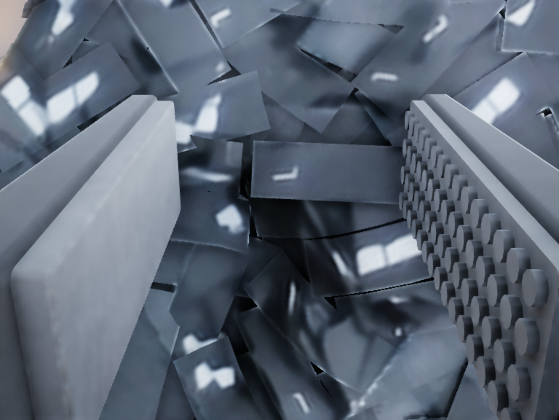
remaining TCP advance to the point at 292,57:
18 mm
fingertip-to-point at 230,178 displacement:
left 11 mm; down 8 mm; forward 11 mm
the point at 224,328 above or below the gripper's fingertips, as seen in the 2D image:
below
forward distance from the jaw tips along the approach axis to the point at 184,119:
15 mm
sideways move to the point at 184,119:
left 20 mm
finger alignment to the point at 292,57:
right 1 mm; up 14 mm
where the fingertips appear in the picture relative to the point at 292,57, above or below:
below
